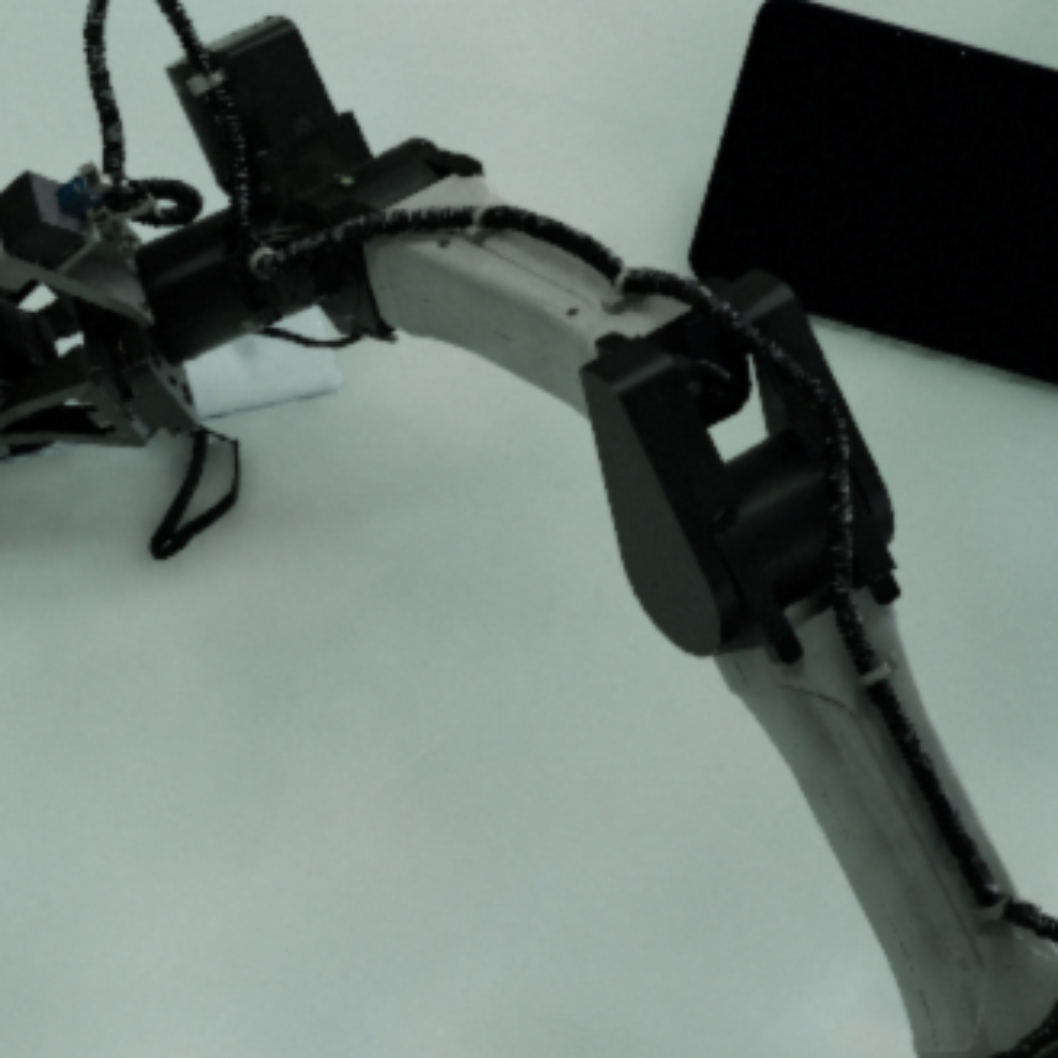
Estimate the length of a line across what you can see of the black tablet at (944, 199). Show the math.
True span: about 15.0 cm
Edge pixels: (905, 340), (988, 48)
Span in the image = sqrt((988 - 905)^2 + (340 - 48)^2) = 304 px
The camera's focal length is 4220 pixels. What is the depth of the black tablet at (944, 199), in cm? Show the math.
Distance = focal length * true span / span in the image = 4220 * 15.0 / 304 = 208.2 cm
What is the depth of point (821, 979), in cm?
185.7
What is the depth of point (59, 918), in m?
1.848
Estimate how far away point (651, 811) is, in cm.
190.5
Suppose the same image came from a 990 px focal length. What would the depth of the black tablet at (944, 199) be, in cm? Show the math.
Distance = focal length * true span / span in the image = 990 * 15.0 / 304 = 48.8 cm
